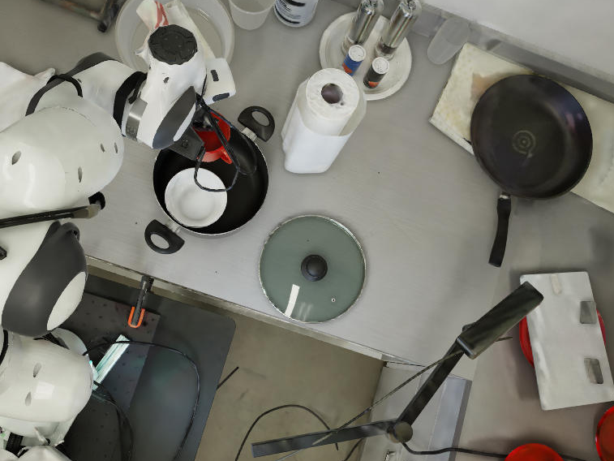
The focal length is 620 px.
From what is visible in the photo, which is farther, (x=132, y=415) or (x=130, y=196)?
(x=130, y=196)

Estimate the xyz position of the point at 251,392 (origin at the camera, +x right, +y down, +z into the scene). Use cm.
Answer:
(-19.8, 58.1, 223.9)

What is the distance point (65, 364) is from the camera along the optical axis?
34.10 inches

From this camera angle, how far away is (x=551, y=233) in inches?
60.17

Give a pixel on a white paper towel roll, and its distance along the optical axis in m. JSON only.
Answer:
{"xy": [337, 107], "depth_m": 1.194}

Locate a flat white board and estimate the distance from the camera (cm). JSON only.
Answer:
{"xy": [573, 332], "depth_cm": 145.9}

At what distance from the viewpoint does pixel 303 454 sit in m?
2.231

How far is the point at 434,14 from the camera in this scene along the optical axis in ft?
4.815

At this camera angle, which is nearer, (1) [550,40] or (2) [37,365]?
(2) [37,365]

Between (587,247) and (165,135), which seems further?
(587,247)

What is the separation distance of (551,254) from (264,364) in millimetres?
1140

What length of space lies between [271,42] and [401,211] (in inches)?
20.13

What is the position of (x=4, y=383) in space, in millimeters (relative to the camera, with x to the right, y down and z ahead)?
(-358, 181, 736)

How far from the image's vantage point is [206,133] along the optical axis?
1.299 meters

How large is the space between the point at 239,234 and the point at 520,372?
28.60 inches

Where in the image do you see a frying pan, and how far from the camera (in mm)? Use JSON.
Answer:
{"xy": [551, 150], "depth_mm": 1559}

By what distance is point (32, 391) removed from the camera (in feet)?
2.745

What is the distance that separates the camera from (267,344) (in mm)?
2276

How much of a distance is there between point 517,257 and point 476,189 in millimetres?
191

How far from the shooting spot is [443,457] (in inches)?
59.40
